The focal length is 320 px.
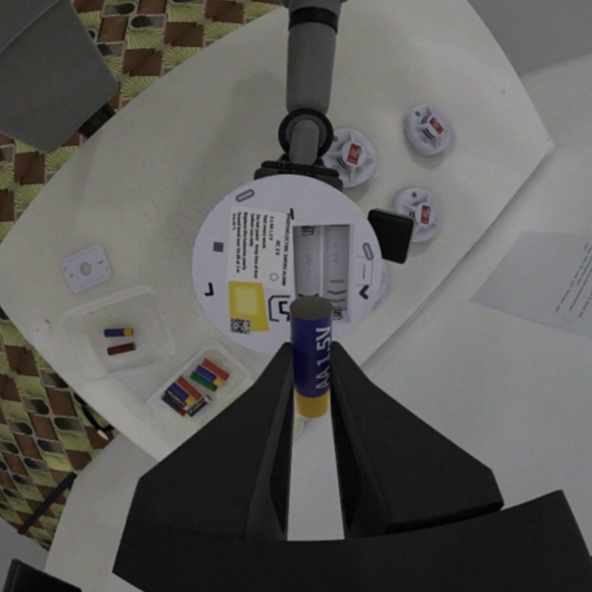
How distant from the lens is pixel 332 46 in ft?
1.004

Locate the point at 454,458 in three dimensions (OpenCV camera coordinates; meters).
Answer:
(0.026, 0.027, 0.045)

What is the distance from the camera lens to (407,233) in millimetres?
260

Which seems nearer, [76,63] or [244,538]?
[244,538]

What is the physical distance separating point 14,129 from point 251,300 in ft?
1.346

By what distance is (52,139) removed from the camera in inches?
13.97

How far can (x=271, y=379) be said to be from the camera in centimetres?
8.1

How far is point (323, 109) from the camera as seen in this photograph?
13.16 inches

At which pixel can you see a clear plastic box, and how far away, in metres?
(155, 345), 0.483 metres

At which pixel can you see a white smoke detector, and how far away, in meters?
[264, 256], 0.154 meters

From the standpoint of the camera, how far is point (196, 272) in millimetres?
158

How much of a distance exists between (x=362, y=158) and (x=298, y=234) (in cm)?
36.7

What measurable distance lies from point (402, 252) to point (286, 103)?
0.230 meters

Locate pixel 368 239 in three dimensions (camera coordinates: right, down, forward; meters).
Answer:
(0.034, -0.027, 0.149)

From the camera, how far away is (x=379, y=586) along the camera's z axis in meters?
0.029

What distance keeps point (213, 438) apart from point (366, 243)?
0.390ft

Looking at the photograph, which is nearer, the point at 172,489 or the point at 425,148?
the point at 172,489

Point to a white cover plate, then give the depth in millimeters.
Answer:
(82, 256), 429 millimeters

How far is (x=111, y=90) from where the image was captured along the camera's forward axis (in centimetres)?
37.7

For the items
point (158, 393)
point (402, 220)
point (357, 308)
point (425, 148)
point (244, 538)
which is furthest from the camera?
point (425, 148)
